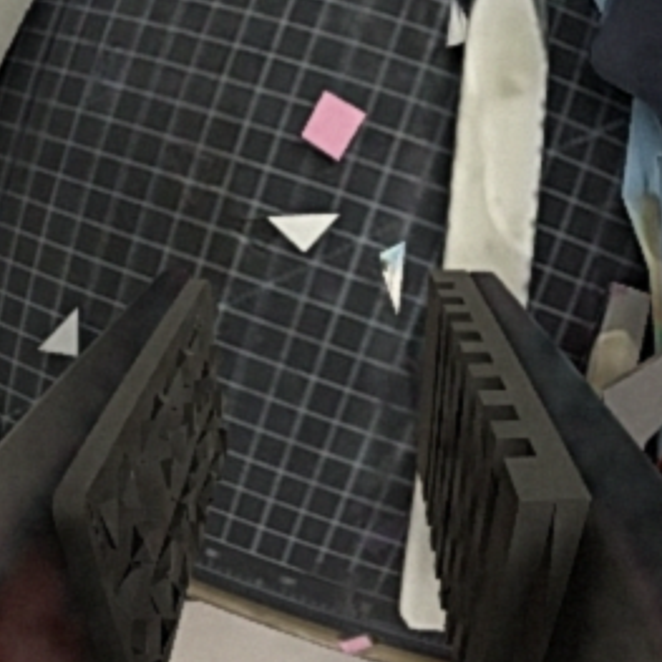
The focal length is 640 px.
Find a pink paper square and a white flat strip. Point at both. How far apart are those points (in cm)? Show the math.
Pink paper square: pixel (336, 114), depth ≈ 16.3 cm
White flat strip: pixel (476, 202), depth ≈ 16.0 cm
Difference in the image plane ≈ 4.3 cm
Depth difference = 16.3 − 16.0 = 0.3 cm
Straight-line distance = √(difference in the image plane² + depth difference²) = √(4.3² + 0.3²) = 4.3 cm
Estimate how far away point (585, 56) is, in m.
0.158
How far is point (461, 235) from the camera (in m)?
0.162
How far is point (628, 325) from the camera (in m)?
0.160
